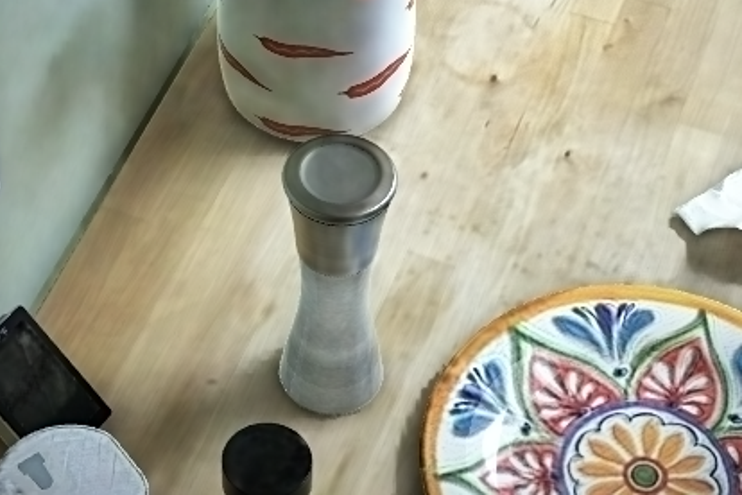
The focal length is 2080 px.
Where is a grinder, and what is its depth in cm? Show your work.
Position in the image: (343, 361)
Opposite edges: (288, 333), (377, 339)
Size in pixels = √((377 - 288)² + (339 - 333)²) = 89 px
Real size ≈ 5.4 cm
Distance from the camera = focal length × real size / size in pixels = 2080 × 5.4 / 89 = 126.2 cm
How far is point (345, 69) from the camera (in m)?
1.381
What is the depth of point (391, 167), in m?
1.172
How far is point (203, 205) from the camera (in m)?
1.405
